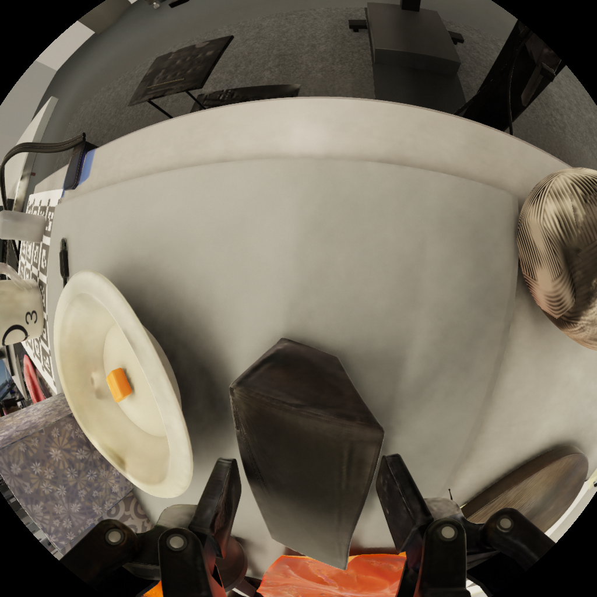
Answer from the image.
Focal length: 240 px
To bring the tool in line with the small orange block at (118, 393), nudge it left.
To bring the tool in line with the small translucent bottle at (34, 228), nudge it left.
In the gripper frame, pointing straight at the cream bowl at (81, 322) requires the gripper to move up.
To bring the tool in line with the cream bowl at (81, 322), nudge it left.
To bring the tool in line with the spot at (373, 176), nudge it right.
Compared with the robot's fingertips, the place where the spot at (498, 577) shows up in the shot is lower.
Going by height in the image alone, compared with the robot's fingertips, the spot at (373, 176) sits higher.
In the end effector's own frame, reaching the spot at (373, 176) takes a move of 0.031 m right, 0.126 m up and 0.029 m forward.
